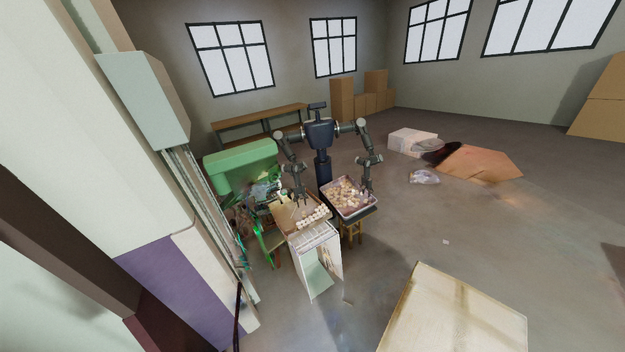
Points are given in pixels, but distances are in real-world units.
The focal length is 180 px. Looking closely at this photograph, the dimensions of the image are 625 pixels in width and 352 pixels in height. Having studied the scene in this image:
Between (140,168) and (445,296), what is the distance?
1.402 metres

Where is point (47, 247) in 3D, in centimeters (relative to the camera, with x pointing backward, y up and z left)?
(-51.6, -20.5, 75.8)

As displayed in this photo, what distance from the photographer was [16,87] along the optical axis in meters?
0.457

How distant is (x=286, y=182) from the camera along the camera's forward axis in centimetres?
308.8

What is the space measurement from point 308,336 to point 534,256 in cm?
202.7

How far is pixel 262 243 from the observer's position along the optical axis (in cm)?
155.6

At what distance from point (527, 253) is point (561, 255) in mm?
240

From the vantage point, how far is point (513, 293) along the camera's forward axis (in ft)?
4.461

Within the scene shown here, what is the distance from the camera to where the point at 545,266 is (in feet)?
4.874

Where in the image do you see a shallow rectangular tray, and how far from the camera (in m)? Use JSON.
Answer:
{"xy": [351, 209], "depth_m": 1.553}

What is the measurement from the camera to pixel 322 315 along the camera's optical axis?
1396 millimetres

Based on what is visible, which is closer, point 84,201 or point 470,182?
point 84,201

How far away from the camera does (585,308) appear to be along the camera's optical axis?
1.235 meters

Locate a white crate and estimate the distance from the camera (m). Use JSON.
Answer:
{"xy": [307, 275], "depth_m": 1.667}

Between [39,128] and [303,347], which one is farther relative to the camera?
[303,347]

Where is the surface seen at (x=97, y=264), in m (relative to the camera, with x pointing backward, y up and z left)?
(-0.646, -0.318, 0.767)

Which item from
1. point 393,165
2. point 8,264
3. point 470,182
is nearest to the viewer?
point 8,264

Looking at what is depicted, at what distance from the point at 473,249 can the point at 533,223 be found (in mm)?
774

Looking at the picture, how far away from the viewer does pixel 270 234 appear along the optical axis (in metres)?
1.682
